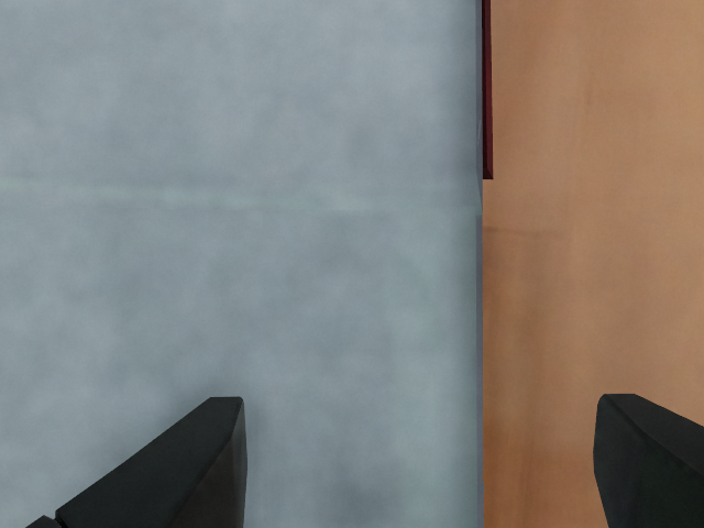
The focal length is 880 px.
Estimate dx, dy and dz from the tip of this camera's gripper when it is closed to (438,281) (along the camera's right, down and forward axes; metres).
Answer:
(0.004, -0.019, 0.016)

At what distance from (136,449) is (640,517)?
0.228ft

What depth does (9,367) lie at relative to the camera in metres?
0.125

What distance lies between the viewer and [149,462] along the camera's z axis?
0.277 ft

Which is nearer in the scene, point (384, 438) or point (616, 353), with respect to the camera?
point (384, 438)

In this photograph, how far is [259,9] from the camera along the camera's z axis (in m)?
0.127

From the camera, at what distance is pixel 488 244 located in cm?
22.6

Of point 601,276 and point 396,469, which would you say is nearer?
point 396,469

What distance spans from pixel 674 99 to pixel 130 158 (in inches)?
6.32

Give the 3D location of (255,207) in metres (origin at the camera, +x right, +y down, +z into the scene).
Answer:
(-0.014, -0.008, 0.124)

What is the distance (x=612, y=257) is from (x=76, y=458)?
148 millimetres

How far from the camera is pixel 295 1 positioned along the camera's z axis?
12.7 cm

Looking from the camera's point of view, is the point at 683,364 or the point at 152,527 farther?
the point at 683,364

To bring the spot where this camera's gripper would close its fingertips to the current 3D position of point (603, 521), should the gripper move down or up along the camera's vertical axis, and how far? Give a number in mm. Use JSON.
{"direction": "down", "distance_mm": 41}

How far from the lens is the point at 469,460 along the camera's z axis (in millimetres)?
126

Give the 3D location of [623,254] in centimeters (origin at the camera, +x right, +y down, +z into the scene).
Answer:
(6.9, -0.2, 22.5)

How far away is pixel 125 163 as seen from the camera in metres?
0.123

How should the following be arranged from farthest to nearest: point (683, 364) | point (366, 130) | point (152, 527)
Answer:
point (683, 364) > point (366, 130) > point (152, 527)

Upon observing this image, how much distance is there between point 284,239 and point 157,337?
0.023 m

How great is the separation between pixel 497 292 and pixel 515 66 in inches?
2.38

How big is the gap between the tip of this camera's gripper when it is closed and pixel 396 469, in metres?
0.019

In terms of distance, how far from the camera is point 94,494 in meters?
0.077

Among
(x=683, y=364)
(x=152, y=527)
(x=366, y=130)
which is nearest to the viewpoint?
(x=152, y=527)

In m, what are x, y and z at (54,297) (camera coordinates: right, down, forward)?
(-0.042, 0.005, 0.125)

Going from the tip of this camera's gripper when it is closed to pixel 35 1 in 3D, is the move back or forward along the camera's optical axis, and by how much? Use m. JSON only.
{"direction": "forward", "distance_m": 0.019}

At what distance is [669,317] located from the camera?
0.222 meters
